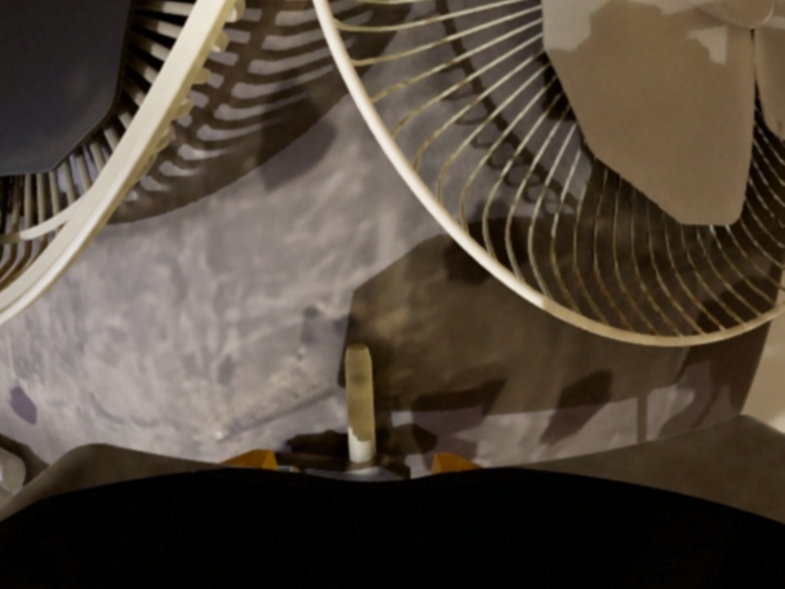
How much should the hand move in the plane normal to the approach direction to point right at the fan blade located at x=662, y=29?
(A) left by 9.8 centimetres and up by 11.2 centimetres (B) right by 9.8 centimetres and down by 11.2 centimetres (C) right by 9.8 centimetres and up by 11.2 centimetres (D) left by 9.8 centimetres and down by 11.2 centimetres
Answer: C
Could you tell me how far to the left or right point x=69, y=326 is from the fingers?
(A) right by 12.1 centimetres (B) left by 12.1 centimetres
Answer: B
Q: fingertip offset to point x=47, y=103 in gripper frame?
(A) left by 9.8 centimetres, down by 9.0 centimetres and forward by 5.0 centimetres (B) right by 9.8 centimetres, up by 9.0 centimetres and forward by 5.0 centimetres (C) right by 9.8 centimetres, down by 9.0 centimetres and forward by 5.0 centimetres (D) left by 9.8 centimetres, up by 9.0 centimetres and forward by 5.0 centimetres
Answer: D
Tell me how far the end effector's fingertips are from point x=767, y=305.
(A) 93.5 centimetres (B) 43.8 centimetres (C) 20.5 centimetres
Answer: C
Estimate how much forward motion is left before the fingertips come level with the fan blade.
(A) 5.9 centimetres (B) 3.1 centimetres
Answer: A
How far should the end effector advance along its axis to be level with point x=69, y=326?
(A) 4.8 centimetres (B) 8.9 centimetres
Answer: A
